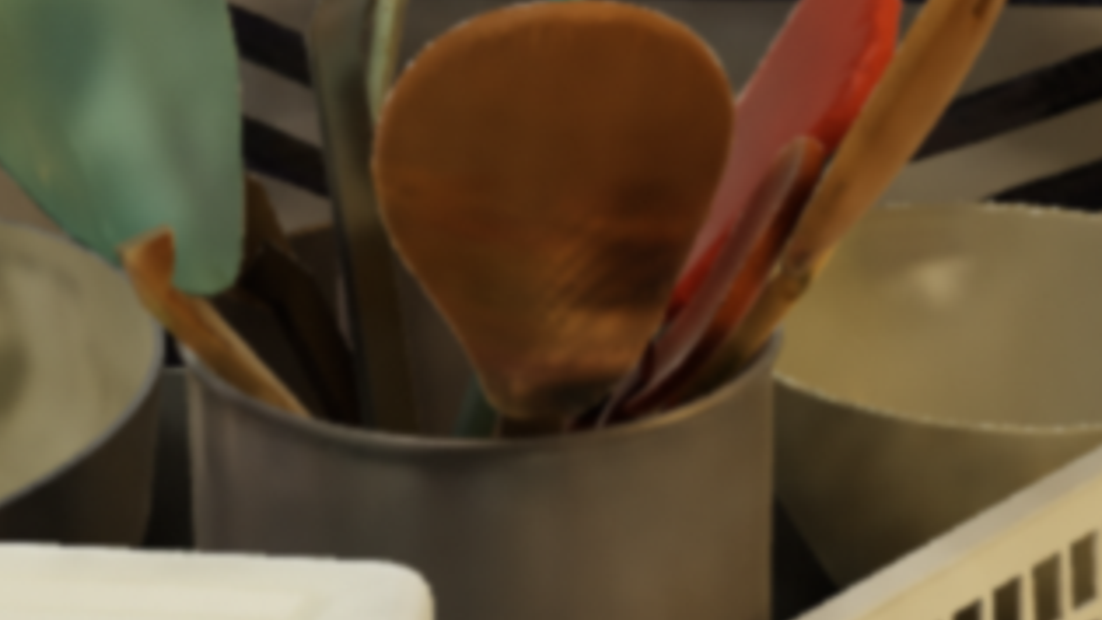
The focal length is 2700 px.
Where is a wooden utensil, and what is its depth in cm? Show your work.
Pixel: (512, 166)
Endpoints: (420, 279), (734, 101)
Size in the image = √((734 − 420)² + (279 − 101)²) = 361 px
Actual size ≈ 6.5 cm
Depth = focal length × actual size ÷ size in the image = 2700 × 6.5 ÷ 361 = 48.6 cm
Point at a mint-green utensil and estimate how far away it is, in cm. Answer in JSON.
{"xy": [47, 12], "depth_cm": 56.0}
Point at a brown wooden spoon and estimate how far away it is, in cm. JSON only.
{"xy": [683, 362], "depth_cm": 55.4}
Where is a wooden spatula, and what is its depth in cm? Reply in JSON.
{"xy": [372, 299], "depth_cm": 60.7}
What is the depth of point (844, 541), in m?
0.702
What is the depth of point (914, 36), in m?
0.483
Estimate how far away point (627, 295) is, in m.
0.487
